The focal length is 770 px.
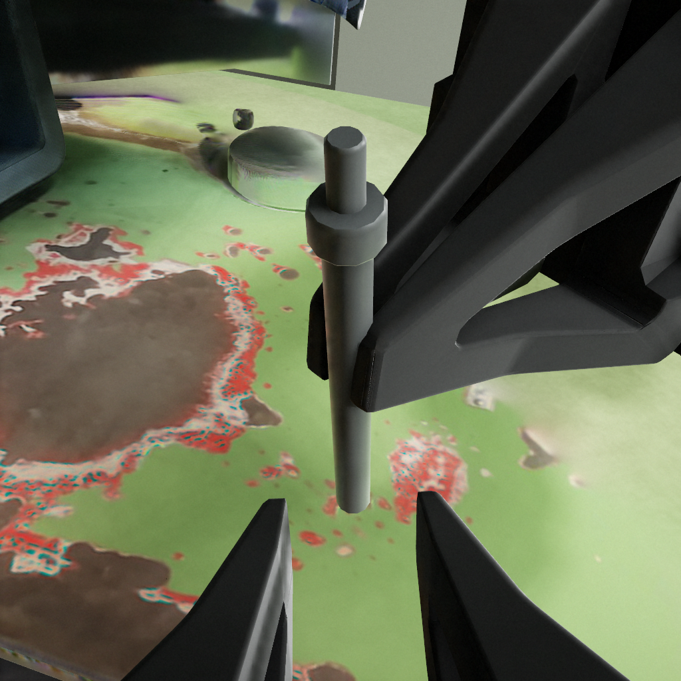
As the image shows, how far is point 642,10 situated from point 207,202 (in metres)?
0.360

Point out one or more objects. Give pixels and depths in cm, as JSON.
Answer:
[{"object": "grey metal rod", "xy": [348, 227], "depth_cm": 7.7}]

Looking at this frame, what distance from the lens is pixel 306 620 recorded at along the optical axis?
226 millimetres

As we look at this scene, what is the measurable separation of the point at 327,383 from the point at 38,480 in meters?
0.118

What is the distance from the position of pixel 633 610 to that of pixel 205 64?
0.378 metres

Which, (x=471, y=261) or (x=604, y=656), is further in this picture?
(x=604, y=656)

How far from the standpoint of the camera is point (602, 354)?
13.4 centimetres

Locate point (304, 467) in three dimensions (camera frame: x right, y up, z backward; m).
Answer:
(-0.013, -0.046, -0.279)

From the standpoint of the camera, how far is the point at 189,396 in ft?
1.008

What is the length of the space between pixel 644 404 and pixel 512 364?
231mm

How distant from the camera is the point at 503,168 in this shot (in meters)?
0.141

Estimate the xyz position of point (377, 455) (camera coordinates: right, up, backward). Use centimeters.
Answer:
(1.4, -4.3, -28.8)

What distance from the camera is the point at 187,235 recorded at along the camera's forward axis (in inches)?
16.63

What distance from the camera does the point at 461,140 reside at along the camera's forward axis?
0.104 m

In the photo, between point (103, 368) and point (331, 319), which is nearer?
point (331, 319)

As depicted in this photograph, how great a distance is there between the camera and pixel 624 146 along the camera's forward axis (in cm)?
9.9

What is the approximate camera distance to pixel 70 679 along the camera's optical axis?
0.687ft
